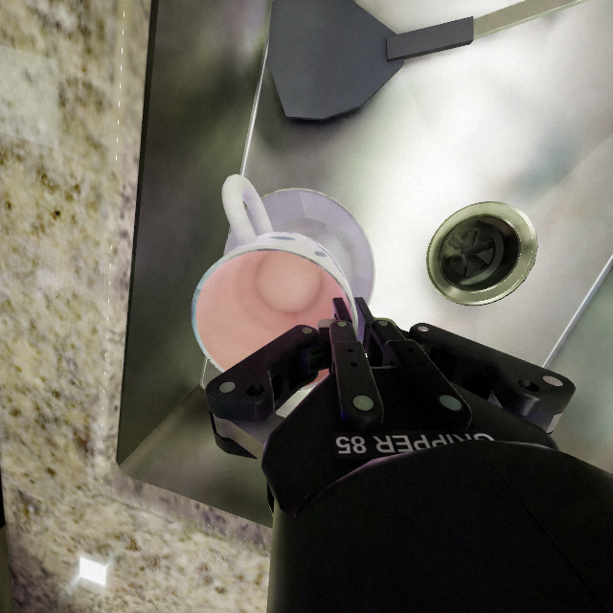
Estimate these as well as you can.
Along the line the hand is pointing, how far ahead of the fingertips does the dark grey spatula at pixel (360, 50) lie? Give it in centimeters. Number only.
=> 13.7
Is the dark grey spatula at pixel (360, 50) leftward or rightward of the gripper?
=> right
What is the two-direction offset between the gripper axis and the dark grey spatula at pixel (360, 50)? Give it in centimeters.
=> right 2.3, up 18.8
